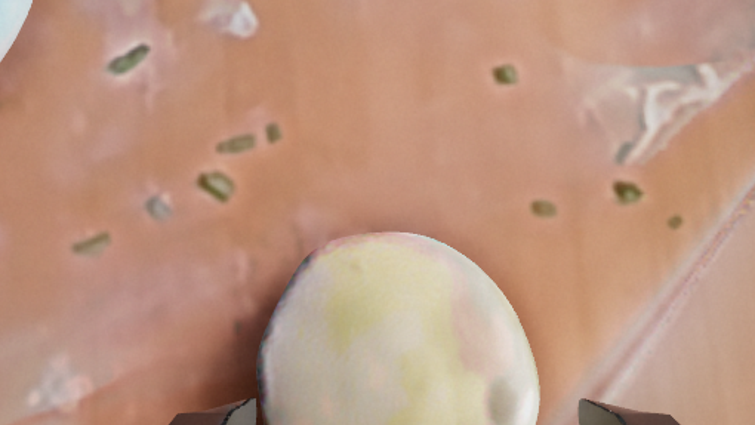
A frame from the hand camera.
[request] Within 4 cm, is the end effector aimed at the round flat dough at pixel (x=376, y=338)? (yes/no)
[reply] yes
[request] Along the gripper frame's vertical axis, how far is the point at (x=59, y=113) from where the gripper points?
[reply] up 8.2 cm
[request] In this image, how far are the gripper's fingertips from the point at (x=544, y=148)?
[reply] 9.7 cm
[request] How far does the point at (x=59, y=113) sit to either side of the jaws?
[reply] left 11.8 cm
